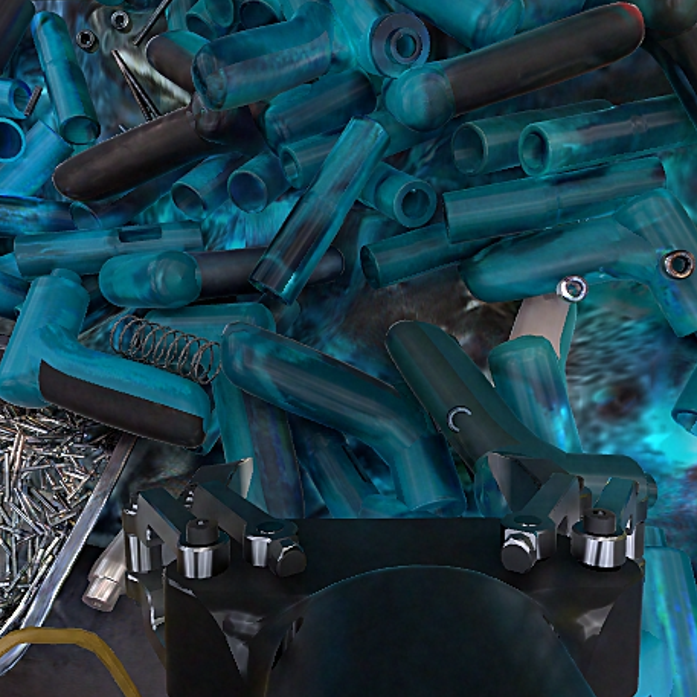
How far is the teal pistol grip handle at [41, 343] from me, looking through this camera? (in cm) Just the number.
34.0
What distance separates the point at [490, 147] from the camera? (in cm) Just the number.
33.3
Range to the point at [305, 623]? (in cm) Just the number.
9.0
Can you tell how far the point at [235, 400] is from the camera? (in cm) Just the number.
33.0
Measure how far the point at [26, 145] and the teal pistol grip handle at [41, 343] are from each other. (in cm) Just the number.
17.4
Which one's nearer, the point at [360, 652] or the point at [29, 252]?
point at [360, 652]
